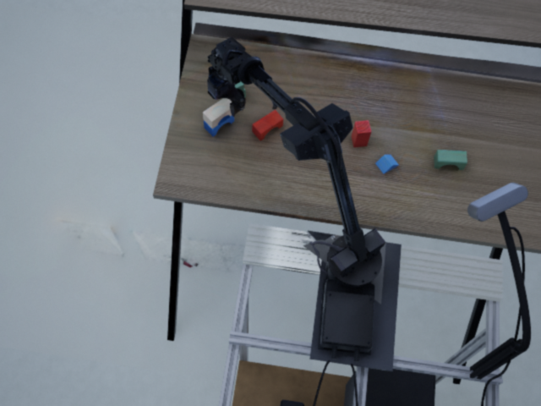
The depth at the blue arch block at (x=215, y=130) is 1.44 m.
The distance between the camera and the red arch block at (x=277, y=121) comes out to 1.44 m.
The green arch block at (x=441, y=156) appears at a camera distance of 1.41 m.
The distance between the camera and the surface at (x=206, y=63) comes out to 1.53 m.
In this image, the depth of the surface at (x=370, y=134) is roughly 1.47 m.
